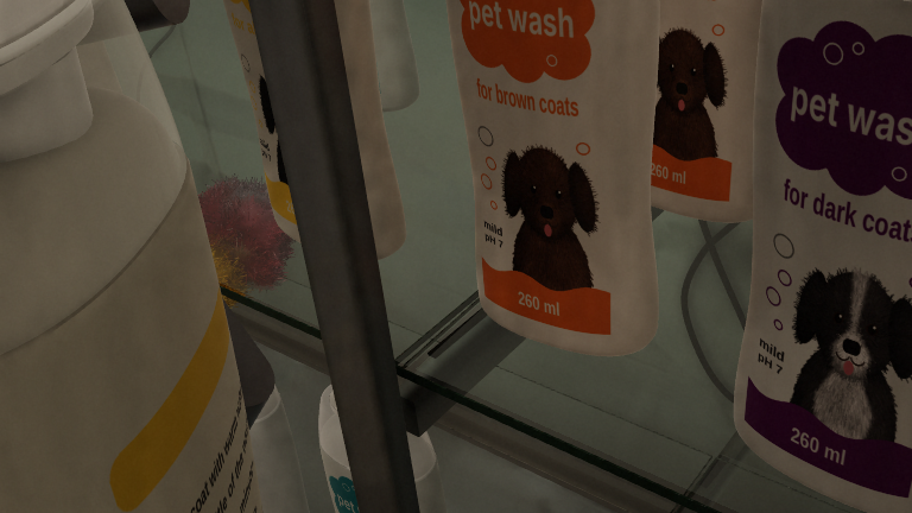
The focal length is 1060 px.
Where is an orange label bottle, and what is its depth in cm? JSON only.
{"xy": [529, 105], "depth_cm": 34.6}
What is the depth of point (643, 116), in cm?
34.3
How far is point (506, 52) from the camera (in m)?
0.340
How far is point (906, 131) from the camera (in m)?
0.252
